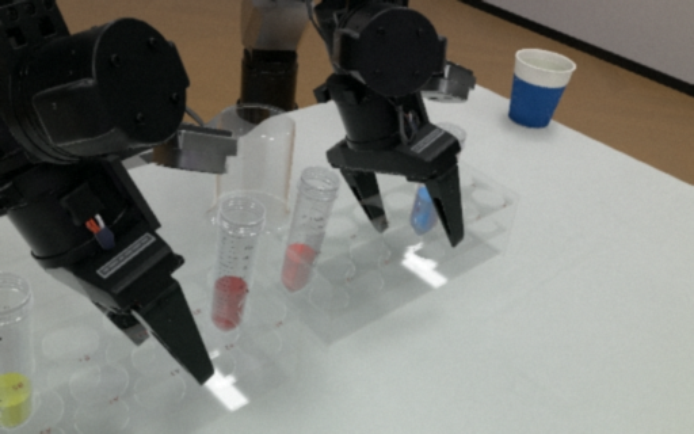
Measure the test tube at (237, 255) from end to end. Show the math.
True size ≈ 6.5 cm
Opposite edges: (235, 291), (243, 195)
Apparent size = √((243 − 235)² + (291 − 195)²) = 96 px
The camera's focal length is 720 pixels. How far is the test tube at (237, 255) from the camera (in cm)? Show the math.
Distance from the camera = focal length × true size ÷ apparent size = 720 × 6.5 ÷ 96 = 48.8 cm
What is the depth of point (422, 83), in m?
0.479
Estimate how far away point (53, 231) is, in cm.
37.6
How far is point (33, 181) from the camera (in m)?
0.360
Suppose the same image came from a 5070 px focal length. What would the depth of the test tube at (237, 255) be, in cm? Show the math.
Distance from the camera = focal length × true size ÷ apparent size = 5070 × 6.5 ÷ 96 = 343.3 cm
